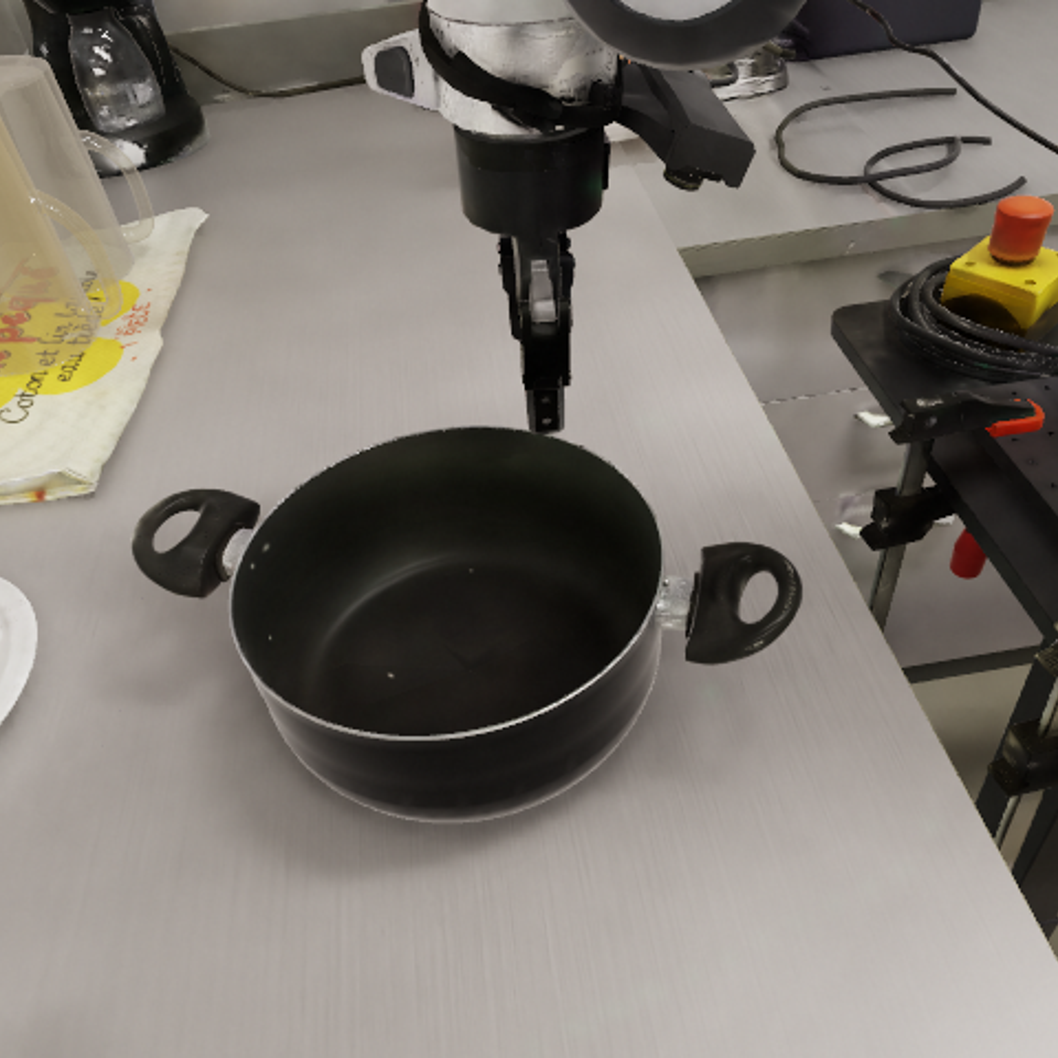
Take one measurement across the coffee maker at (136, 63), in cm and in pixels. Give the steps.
Real size ~ 12.2 cm
Opposite edges: (75, 76), (171, 57)
Apparent size = sqrt((171 - 75)**2 + (76 - 57)**2) = 98 px
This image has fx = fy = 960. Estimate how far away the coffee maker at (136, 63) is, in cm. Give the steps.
Distance = focal length * real size / apparent size = 960 * 12.2 / 98 = 119.5 cm
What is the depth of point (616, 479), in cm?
58.2
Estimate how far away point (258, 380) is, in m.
0.873
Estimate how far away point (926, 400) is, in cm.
64.0
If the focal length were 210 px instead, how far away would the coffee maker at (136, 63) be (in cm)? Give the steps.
Distance = focal length * real size / apparent size = 210 * 12.2 / 98 = 26.1 cm
